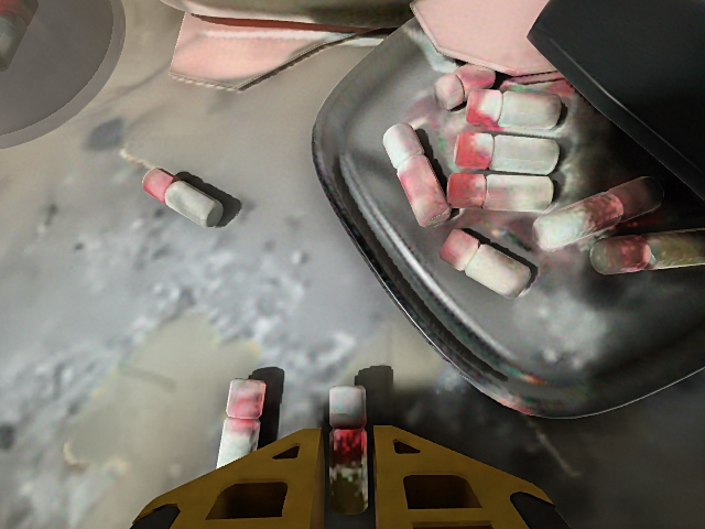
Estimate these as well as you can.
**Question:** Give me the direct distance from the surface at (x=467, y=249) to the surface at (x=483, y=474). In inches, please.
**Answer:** Close to 1.7 in.

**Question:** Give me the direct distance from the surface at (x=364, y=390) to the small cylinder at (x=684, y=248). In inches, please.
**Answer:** Close to 3.0 in.

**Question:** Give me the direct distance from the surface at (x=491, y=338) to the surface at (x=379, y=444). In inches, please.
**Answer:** Close to 1.4 in.

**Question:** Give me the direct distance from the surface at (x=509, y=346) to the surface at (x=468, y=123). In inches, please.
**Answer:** Close to 2.2 in.

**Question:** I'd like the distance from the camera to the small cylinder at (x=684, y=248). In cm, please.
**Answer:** Maybe 8.6 cm.

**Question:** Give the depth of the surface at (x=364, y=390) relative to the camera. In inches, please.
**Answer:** 3.6 in or so.

